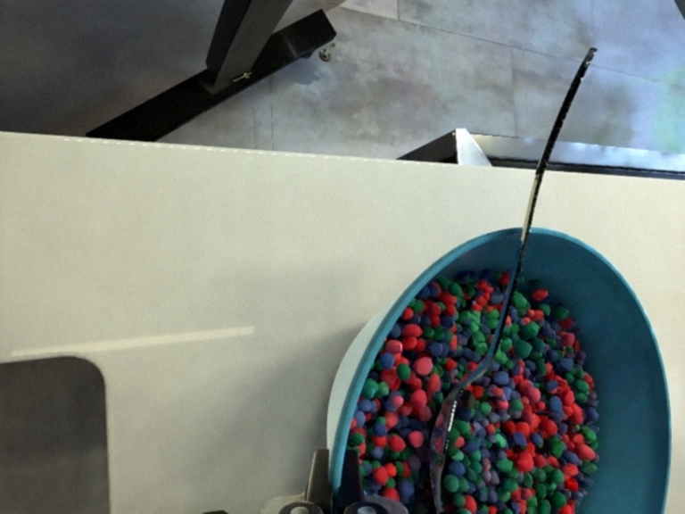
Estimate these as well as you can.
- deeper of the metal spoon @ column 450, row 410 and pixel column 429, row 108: Pixel column 429, row 108
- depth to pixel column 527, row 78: 1504 mm
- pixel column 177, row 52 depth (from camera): 1016 mm
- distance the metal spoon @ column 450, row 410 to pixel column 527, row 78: 1641 mm
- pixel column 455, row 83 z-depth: 1366 mm
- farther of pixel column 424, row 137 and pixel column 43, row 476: Pixel column 424, row 137
